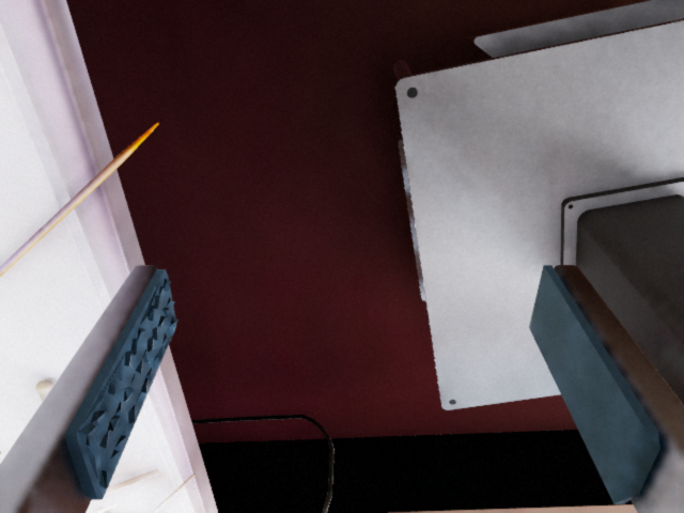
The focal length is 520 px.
Along the camera's viewing axis, the thin brown stick @ <112, 167> is eight inches out.
The camera's distance to pixel <522, 430> comes out to fifty-three inches.
A string stretched from pixel <522, 430> to the thin brown stick @ <112, 167> would measure fifty-four inches.
